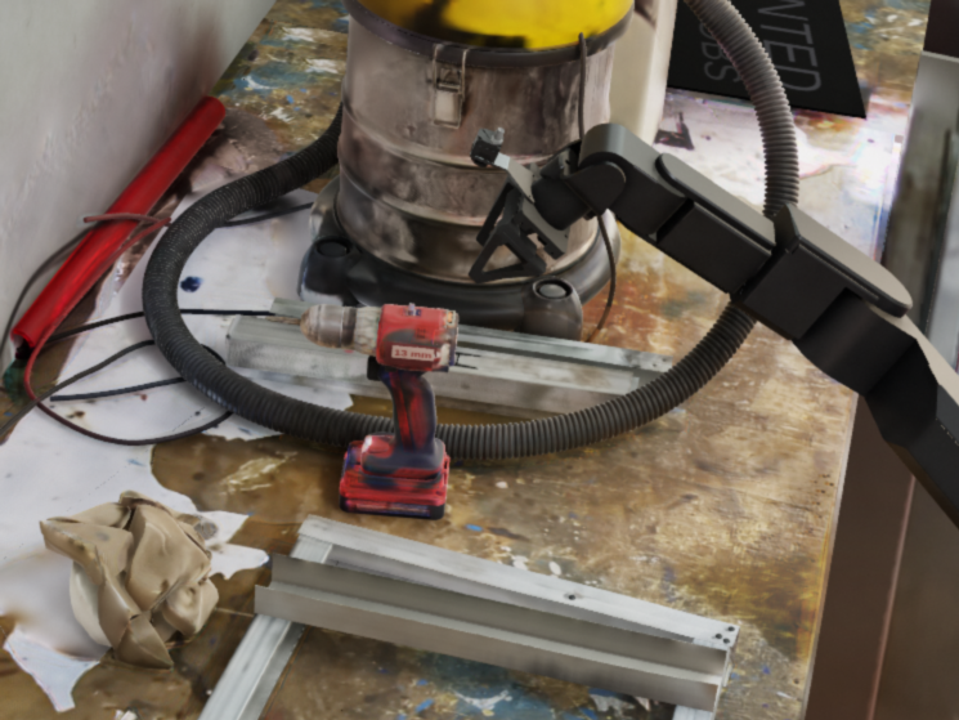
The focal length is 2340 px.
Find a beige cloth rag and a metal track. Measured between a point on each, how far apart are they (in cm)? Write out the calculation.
Beige cloth rag: pixel (144, 581), depth ≈ 219.8 cm
Metal track: pixel (613, 670), depth ≈ 218.6 cm
Offset across the image ≈ 44.9 cm
Depth offset = 219.8 - 218.6 = 1.2 cm
Total distance = sqrt(offset across the image^2 + depth offset^2) = sqrt(44.9^2 + 1.2^2) = 44.9 cm
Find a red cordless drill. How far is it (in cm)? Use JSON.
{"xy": [385, 464], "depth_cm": 242.6}
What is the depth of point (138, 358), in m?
2.630
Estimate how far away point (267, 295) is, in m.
2.764
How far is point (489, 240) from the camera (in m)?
2.331
